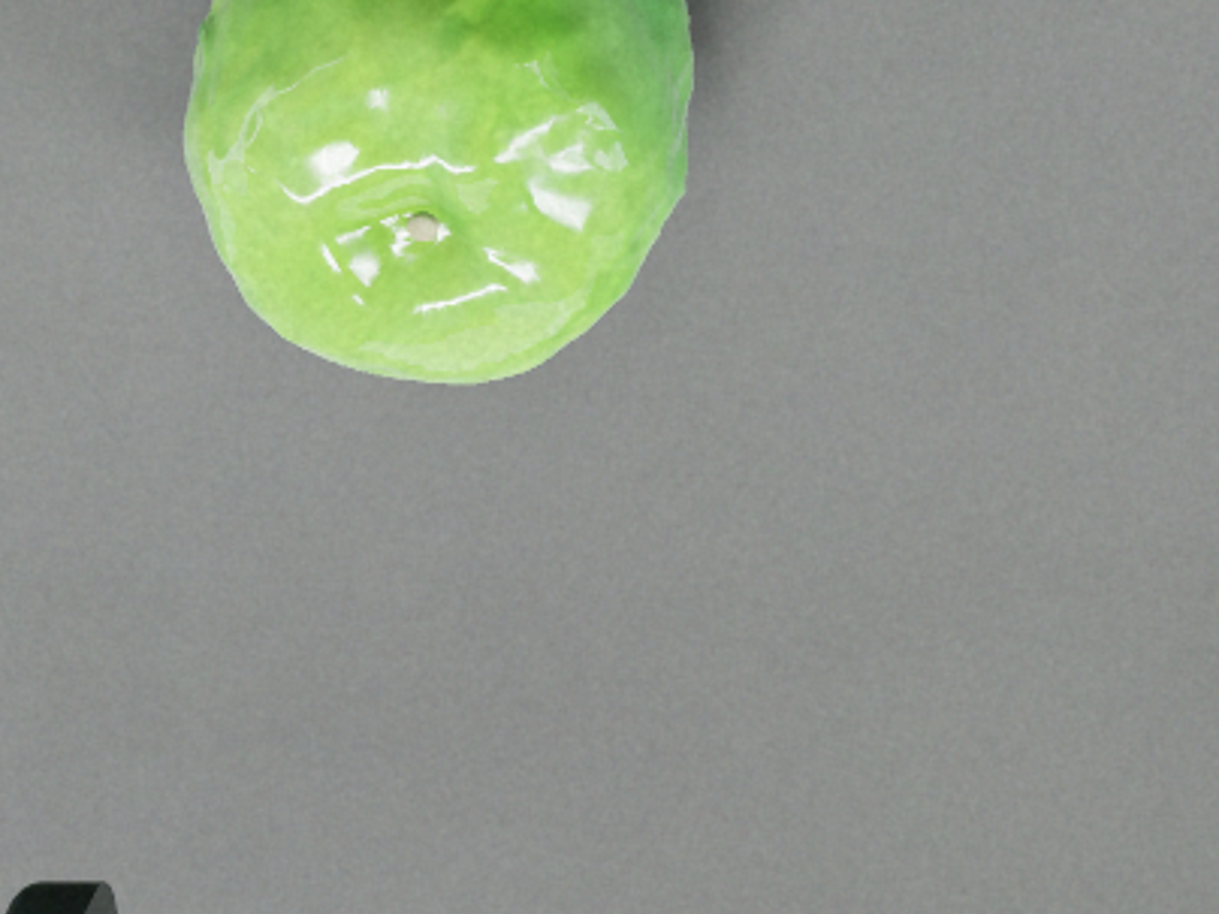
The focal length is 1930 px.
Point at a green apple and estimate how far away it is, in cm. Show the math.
Position in the image: (351, 128)
Edge pixels: (190, 89), (684, 124)
Apparent size = √((684 − 190)² + (124 − 89)²) = 495 px
Physical size ≈ 6.9 cm
Depth = focal length × physical size ÷ apparent size = 1930 × 6.9 ÷ 495 = 26.9 cm
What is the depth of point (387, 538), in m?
0.39
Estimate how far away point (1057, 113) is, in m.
0.33
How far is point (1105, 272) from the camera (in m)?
0.35
